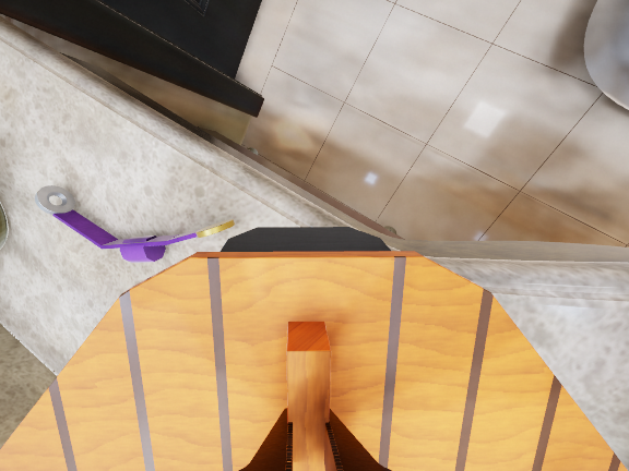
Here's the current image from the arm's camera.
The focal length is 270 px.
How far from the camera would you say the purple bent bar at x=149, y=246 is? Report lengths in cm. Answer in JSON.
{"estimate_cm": 22.2}
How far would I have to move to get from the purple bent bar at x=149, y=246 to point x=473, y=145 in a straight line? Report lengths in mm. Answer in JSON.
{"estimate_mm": 931}
